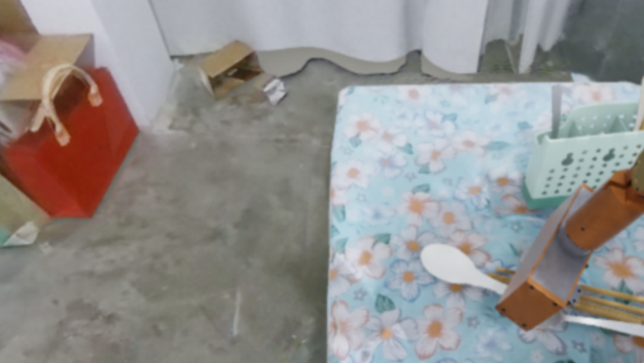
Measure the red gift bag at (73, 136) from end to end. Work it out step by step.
Actual size ~ 41.5 cm
Opposite edges: (35, 200), (112, 75)
Apparent size = sqrt((112 - 35)**2 + (200 - 75)**2) = 147 px
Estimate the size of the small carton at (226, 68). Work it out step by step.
Actual size ~ 21.0 cm
Opposite edges: (203, 82), (256, 51)
Apparent size = sqrt((256 - 203)**2 + (82 - 51)**2) = 61 px
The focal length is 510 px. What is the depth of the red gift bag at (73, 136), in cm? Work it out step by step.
Depth = focal length * actual size / apparent size = 510 * 41.5 / 147 = 144.0 cm
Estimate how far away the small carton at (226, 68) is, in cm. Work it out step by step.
Depth = focal length * actual size / apparent size = 510 * 21.0 / 61 = 175.6 cm
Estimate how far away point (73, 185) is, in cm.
136.7
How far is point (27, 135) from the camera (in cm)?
129.7
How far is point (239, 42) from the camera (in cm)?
179.4
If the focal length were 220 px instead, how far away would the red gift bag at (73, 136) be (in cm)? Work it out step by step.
Depth = focal length * actual size / apparent size = 220 * 41.5 / 147 = 62.1 cm
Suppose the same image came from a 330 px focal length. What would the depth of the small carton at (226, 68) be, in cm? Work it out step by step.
Depth = focal length * actual size / apparent size = 330 * 21.0 / 61 = 113.6 cm
